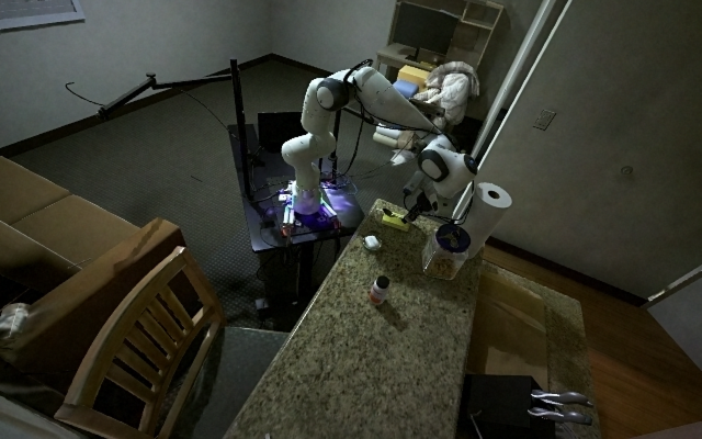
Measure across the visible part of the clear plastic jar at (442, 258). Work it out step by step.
Real size ≈ 14.0 cm
Edge pixels: (425, 247), (459, 269)
Apparent size = √((459 - 425)² + (269 - 247)²) = 40 px
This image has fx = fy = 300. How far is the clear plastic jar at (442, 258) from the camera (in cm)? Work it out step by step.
Distance = focal length × real size / apparent size = 300 × 14.0 / 40 = 105.0 cm
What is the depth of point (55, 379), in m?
1.116
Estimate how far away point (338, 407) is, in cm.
74.7
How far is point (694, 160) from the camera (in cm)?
171.6
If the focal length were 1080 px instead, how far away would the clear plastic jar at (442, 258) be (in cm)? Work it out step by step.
Distance = focal length × real size / apparent size = 1080 × 14.0 / 40 = 378.0 cm
